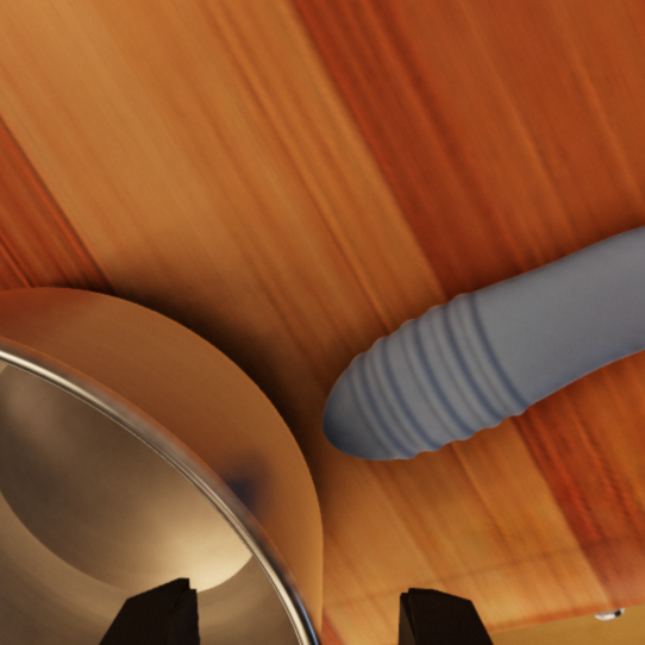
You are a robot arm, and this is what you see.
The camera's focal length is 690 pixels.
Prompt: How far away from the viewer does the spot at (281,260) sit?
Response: Around 124 millimeters.

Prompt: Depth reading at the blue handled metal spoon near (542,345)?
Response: Around 108 millimeters.

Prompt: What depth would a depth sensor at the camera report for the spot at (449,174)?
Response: Around 110 millimeters.

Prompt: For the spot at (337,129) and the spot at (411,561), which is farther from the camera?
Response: The spot at (411,561).

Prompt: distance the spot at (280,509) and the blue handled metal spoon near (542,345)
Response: Around 48 millimeters.

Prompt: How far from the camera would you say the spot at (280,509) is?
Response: Around 108 millimeters.

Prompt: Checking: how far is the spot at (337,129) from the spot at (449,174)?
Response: Around 20 millimeters.

